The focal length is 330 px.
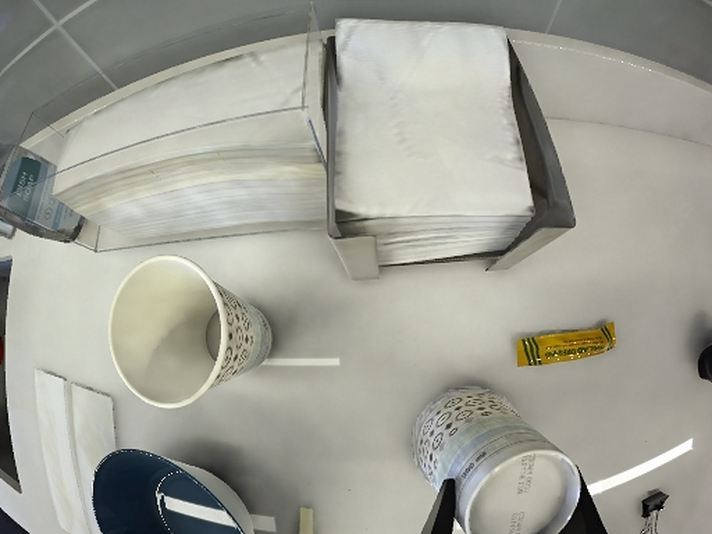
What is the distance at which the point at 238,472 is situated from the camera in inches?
9.55

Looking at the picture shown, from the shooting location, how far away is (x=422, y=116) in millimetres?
194

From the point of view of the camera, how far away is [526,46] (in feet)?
0.671

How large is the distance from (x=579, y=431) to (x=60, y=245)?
0.634 metres

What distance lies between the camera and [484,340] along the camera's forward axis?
0.252 meters

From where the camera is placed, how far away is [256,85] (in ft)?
0.599

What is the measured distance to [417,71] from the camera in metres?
0.193

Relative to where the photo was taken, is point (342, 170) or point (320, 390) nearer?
point (342, 170)

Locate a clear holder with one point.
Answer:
(162, 188)

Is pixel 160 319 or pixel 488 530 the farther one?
pixel 160 319

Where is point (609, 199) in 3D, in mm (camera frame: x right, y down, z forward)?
(266, -71, 268)

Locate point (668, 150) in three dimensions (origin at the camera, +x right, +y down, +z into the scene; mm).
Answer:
(411, -153, 274)

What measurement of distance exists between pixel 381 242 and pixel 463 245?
6.3 centimetres

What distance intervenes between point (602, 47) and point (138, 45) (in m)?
0.410

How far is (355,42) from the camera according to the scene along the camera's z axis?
0.614 feet

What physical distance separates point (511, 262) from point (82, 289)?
453 mm

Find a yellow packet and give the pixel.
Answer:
(538, 348)

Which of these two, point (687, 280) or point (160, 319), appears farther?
point (687, 280)

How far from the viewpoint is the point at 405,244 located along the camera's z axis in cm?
22.6

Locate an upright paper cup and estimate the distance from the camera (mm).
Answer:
[191,337], 242 mm
